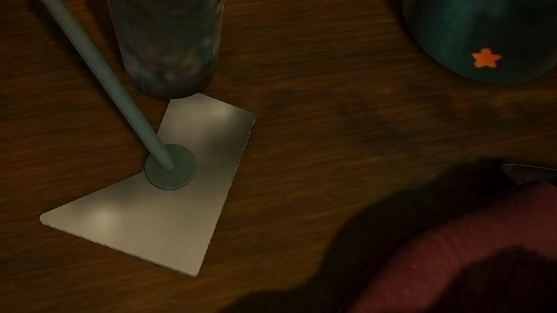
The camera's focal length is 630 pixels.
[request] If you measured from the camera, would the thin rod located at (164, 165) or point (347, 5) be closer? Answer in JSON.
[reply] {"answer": "thin rod located at (164, 165)"}
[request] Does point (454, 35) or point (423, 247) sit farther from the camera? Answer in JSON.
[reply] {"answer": "point (454, 35)"}
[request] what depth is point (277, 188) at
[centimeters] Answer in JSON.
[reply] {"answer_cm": 27.2}
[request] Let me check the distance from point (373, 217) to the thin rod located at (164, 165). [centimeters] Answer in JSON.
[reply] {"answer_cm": 9.2}
